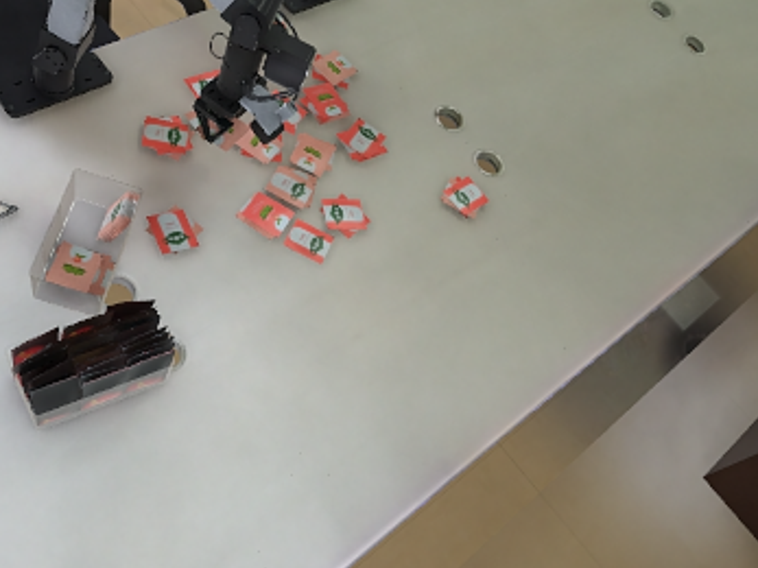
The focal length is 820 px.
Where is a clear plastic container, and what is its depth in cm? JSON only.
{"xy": [75, 226], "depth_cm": 131.7}
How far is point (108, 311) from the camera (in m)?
1.17
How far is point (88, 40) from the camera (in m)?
1.32
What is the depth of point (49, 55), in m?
1.30
